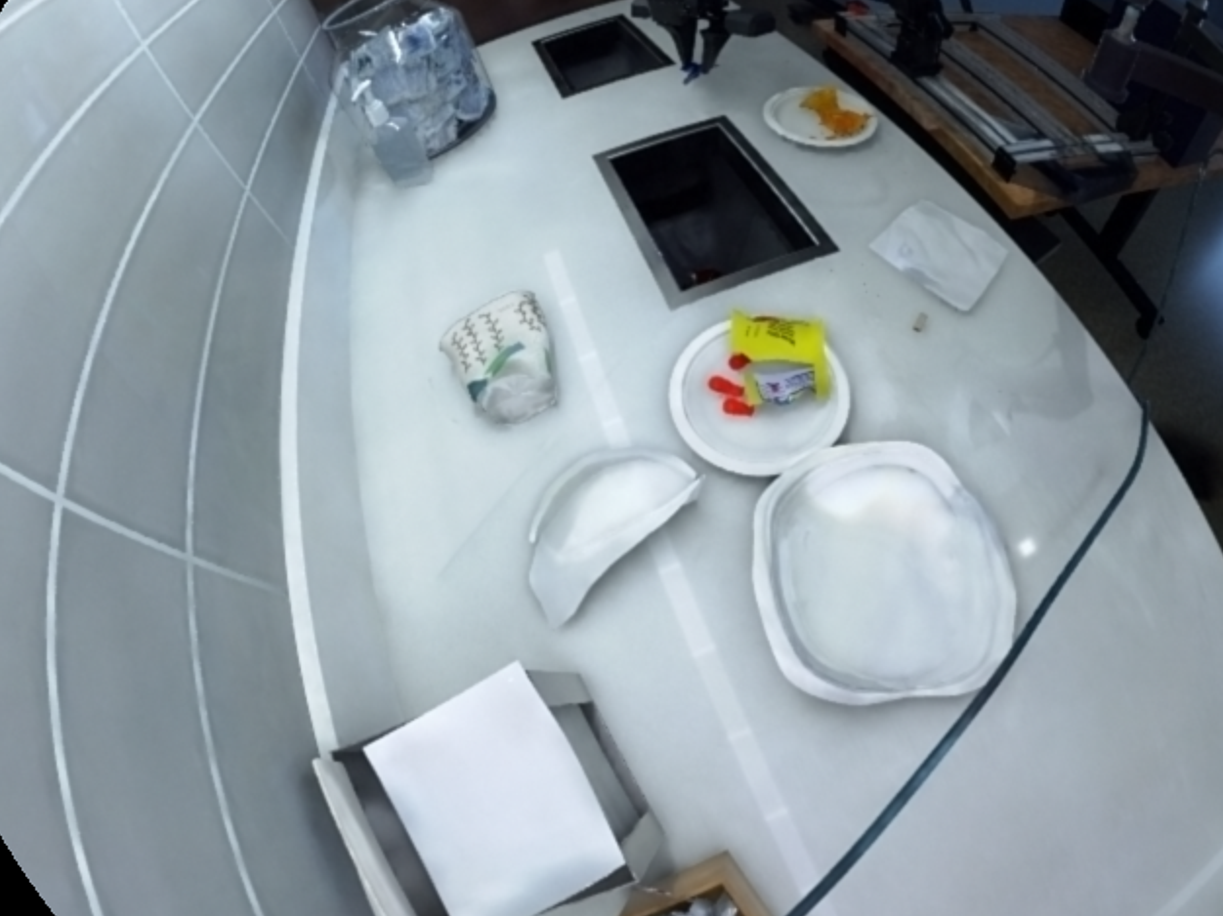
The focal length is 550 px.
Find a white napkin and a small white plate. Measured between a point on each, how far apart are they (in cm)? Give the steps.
White napkin: at (971, 256), depth ≈ 51.6 cm
Small white plate: at (811, 430), depth ≈ 44.6 cm
Offset across the image ≈ 26.8 cm
Depth offset = 51.6 − 44.6 = 7.0 cm
Distance = √(offset across the image² + depth offset²) = √(26.8² + 7.0²) = 27.7 cm
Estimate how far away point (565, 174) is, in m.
0.636
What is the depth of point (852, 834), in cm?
31.1
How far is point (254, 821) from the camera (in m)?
0.186
